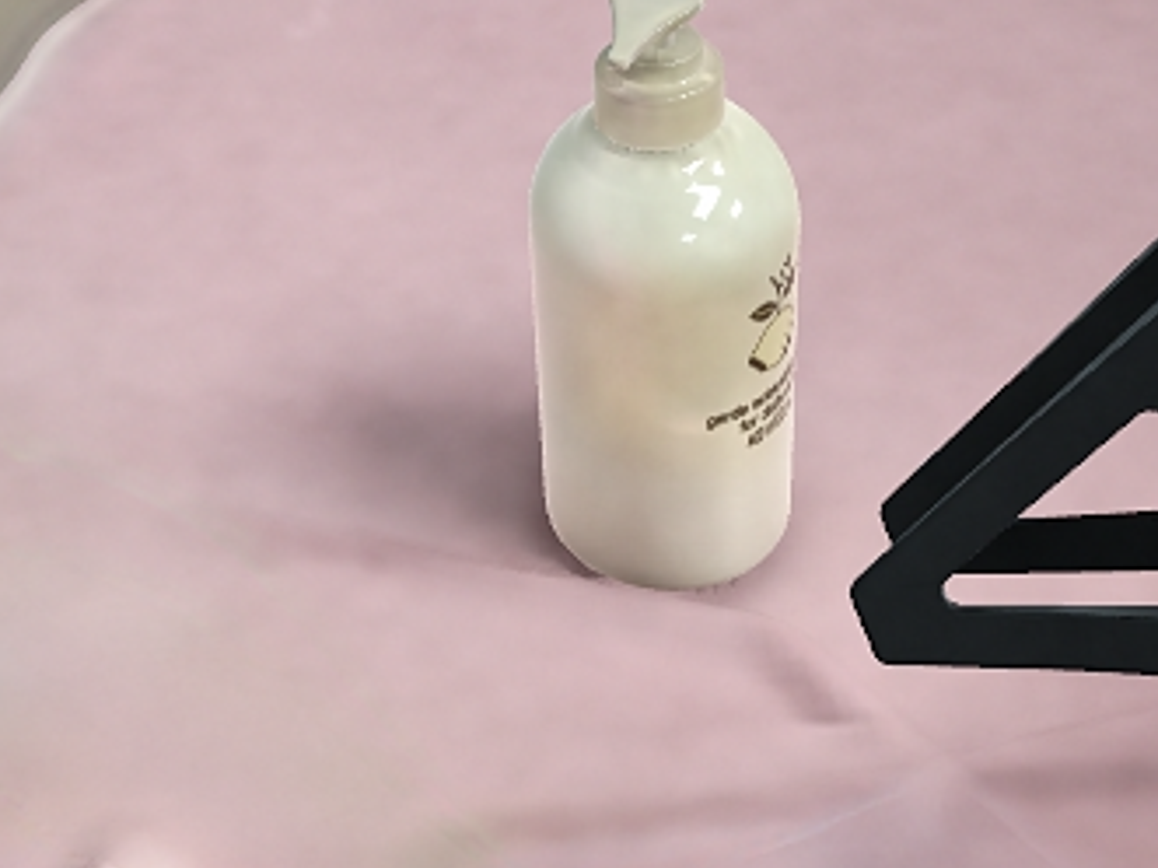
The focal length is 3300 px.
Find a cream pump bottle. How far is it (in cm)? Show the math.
Pixel: (676, 404)
Opposite edges: (535, 344), (793, 344)
Apparent size = 793 - 535 = 258 px
Real size: about 6.8 cm
Distance from the camera = focal length * real size / apparent size = 3300 * 6.8 / 258 = 87.0 cm
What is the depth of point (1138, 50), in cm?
107.5
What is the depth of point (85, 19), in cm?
113.7
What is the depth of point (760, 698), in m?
0.87
